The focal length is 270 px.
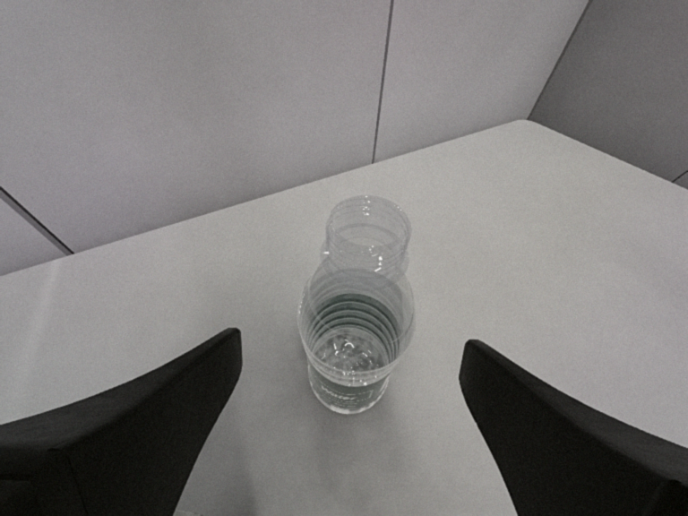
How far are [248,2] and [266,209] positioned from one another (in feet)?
0.650

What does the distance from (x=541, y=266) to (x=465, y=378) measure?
26.0cm

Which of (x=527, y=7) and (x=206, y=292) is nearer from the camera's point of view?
(x=206, y=292)

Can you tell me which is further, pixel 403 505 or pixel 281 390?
pixel 281 390

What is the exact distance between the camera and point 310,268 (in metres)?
0.290

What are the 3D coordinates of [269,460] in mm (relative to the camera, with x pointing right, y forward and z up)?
(-50, 182, -137)

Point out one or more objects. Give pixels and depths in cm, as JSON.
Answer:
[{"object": "clear water bottle", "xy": [350, 347], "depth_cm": 11.2}]

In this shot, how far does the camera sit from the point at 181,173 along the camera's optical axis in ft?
1.021

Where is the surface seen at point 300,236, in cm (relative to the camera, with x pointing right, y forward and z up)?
(-5.1, 31.9, 2.5)

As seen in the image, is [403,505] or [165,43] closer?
[403,505]

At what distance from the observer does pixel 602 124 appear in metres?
0.492

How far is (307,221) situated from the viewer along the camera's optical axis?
337 mm

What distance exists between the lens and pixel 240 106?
0.971 feet

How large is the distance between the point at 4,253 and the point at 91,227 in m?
0.075

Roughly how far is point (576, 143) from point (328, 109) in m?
0.464

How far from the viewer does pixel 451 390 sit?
21.5cm

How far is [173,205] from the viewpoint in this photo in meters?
0.331

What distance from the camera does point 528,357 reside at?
23.3 cm
